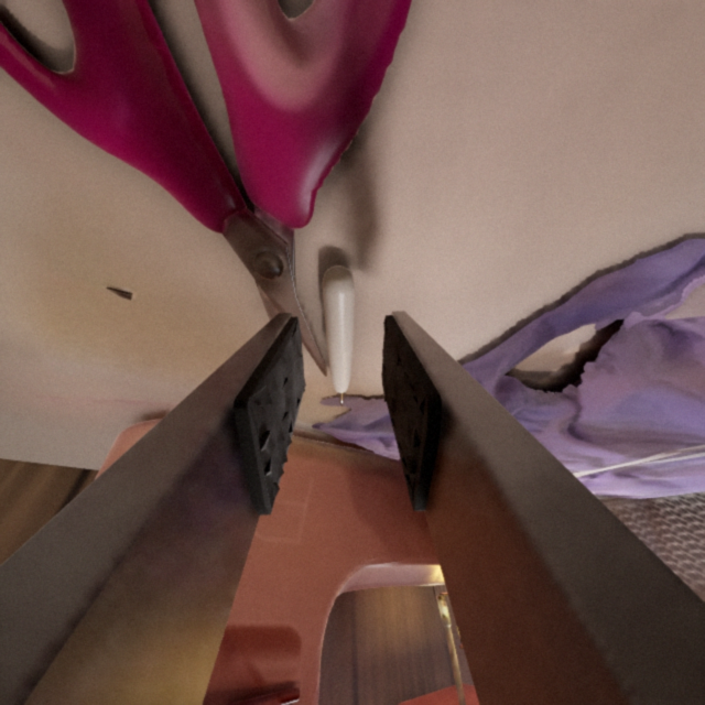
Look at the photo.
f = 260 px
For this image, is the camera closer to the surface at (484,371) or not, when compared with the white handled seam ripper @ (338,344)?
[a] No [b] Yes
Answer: a
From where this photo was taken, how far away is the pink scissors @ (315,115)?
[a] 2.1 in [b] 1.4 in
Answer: a
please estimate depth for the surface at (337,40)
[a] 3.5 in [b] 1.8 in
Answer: b
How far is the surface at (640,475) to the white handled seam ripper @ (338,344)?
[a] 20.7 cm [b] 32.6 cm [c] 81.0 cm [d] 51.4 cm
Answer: b
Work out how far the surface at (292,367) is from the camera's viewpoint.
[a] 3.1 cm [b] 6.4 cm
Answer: b
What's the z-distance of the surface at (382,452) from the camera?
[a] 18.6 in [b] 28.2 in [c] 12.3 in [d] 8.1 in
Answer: d
